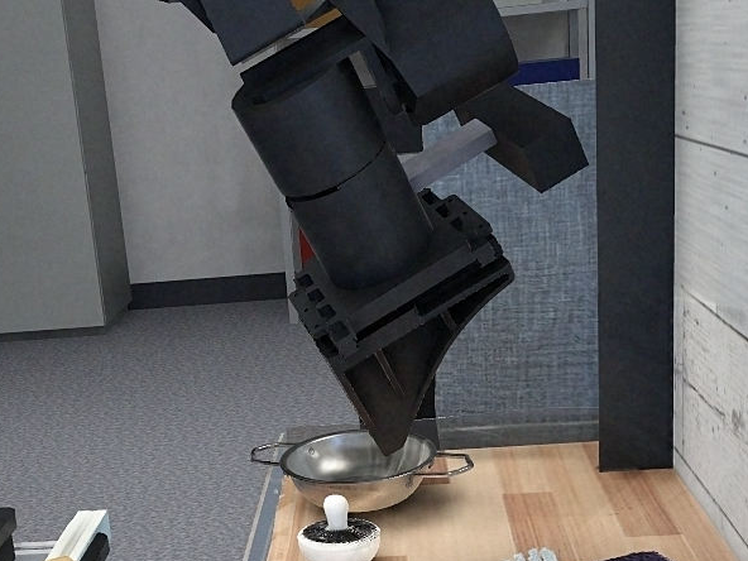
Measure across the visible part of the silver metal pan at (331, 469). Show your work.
Actual size ≈ 11.2 cm
Edges: (288, 477), (471, 460)
Size in pixels = √((471 - 288)² + (477 - 460)²) = 184 px
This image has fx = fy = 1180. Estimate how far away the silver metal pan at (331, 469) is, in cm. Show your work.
Distance = focal length · actual size / size in pixels = 1180 · 11.2 / 184 = 71.8 cm
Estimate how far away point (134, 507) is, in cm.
246.6
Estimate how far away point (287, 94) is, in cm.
51.5
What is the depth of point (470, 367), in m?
0.823
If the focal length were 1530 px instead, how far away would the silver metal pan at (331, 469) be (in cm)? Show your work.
Distance = focal length · actual size / size in pixels = 1530 · 11.2 / 184 = 93.1 cm
